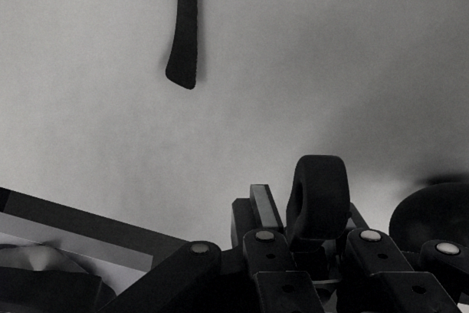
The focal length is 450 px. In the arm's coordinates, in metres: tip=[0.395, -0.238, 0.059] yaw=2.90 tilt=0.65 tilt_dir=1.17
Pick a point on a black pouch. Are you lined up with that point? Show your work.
Black pouch: pixel (37, 302)
Going straight down, the gripper lands at: (294, 12)
Offset right in the image ~ -0.204 m
Offset up in the image ~ -0.290 m
Image right, in the arm's axes = (cos(yaw), sin(yaw)) = (cos(2.90), sin(2.90)) = (-0.971, 0.239)
Image up, in the arm's axes = (-sin(yaw), cos(yaw)) = (-0.239, -0.971)
Move = offset right * image right + offset up * image up = -0.204 * (-0.971, 0.239) + (-0.290) * (-0.239, -0.971) = (0.267, 0.233) m
New position = tip + move = (0.395, -0.238) + (0.267, 0.233) = (0.662, -0.005) m
Length of the move = sqrt(0.267**2 + 0.233**2) = 0.354 m
Lined up (within 0.02 m)? 0.354 >= 0.02, so no
